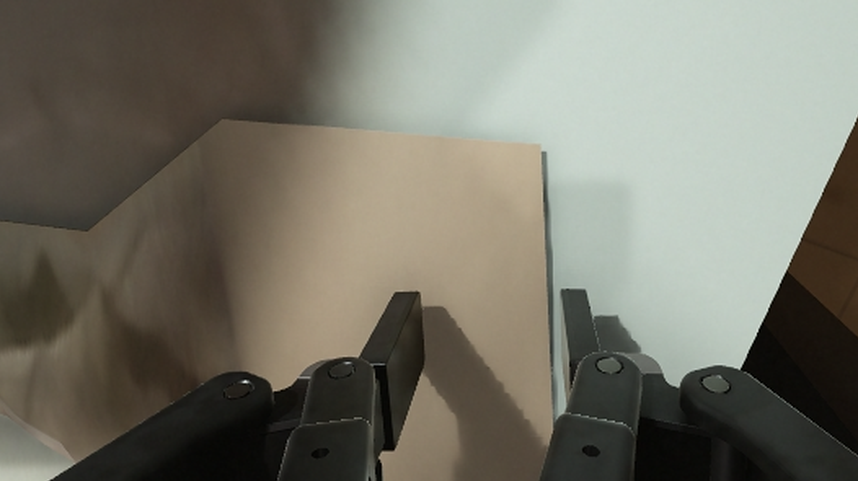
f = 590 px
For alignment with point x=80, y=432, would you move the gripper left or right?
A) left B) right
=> A) left
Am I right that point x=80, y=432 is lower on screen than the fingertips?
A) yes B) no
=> A) yes
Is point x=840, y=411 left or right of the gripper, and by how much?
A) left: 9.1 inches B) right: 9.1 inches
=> B) right: 9.1 inches
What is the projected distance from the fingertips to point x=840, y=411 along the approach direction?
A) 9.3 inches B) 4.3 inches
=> A) 9.3 inches
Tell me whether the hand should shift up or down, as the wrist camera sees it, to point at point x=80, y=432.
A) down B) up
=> A) down
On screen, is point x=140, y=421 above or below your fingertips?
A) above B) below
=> B) below
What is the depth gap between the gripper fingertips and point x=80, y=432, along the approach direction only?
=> 0.2 inches
